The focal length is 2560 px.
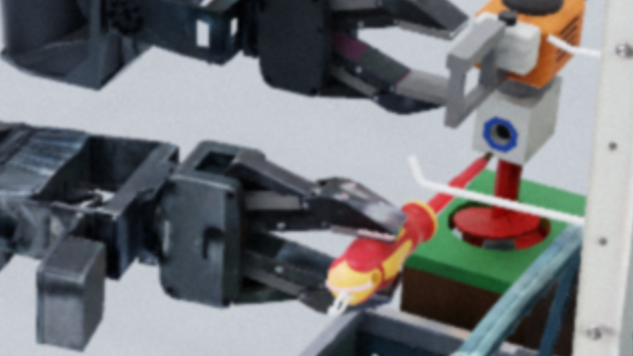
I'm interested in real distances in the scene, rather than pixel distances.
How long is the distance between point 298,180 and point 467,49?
0.422 ft

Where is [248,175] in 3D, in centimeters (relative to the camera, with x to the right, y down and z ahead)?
(-3.9, -0.1, 144.9)

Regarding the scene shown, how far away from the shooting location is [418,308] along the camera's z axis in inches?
64.52

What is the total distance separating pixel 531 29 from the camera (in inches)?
60.58

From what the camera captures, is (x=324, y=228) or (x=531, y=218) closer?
(x=324, y=228)

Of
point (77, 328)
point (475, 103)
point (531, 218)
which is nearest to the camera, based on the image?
point (77, 328)

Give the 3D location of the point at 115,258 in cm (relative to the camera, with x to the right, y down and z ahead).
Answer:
(-11.5, 4.6, 146.0)

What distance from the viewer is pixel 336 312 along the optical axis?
1.398 metres

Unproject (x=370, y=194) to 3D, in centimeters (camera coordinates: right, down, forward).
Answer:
(3.1, 0.9, 145.0)

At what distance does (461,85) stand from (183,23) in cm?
28.0

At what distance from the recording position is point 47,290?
138.3 cm

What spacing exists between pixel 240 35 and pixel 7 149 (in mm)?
264

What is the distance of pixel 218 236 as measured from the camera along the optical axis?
4.764ft

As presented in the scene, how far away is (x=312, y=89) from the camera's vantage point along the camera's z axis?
1.709m

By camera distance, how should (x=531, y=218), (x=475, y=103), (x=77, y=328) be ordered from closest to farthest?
(x=77, y=328) → (x=475, y=103) → (x=531, y=218)

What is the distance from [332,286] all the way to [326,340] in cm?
15.6

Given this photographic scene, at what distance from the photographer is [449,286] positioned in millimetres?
1619

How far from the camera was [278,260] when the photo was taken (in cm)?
146.5

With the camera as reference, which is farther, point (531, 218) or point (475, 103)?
point (531, 218)

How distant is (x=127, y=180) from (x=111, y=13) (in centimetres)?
26.9

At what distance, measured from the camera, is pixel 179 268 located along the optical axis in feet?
4.822

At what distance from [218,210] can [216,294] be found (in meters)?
0.055
